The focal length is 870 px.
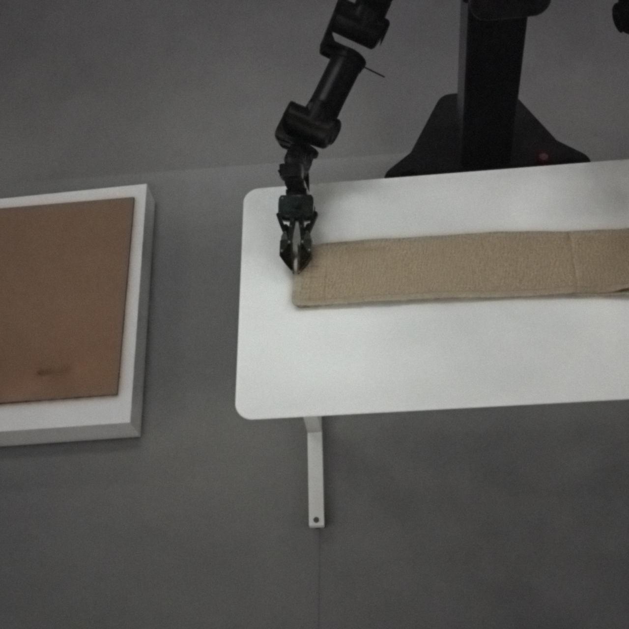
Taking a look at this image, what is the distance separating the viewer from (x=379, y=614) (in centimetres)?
231.3

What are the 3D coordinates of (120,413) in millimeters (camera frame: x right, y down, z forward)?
(-575, 293, 2576)

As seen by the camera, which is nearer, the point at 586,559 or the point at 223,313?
the point at 586,559

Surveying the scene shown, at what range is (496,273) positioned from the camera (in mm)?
1878

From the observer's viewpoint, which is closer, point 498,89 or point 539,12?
point 539,12

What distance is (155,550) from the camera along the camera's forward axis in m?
2.469

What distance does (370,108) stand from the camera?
322.8 cm

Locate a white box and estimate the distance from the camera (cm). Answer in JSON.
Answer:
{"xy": [111, 412], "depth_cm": 258.1}

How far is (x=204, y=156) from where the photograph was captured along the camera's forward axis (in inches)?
126.05

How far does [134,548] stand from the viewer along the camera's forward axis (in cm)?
247.9

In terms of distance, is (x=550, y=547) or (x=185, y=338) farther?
(x=185, y=338)

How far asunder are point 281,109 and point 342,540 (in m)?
1.654

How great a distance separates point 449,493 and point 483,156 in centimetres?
99.8

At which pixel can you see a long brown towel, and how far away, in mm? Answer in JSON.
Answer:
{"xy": [469, 268], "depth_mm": 1894}

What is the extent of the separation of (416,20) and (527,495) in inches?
77.15

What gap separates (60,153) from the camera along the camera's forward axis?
129.47 inches

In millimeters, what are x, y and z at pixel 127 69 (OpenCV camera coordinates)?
(-751, -983, 3482)

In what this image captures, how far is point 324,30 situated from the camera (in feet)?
11.375

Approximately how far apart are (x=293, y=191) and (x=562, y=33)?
1870 mm
